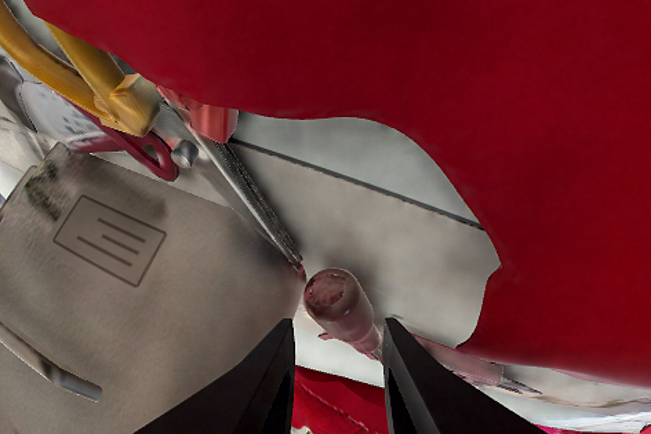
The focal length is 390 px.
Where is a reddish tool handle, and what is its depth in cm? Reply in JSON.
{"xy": [326, 294], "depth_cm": 13.4}
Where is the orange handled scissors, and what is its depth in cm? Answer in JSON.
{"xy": [126, 109], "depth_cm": 8.7}
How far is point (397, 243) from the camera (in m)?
0.12
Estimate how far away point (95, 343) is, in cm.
10.5
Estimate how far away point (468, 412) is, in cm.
5.5
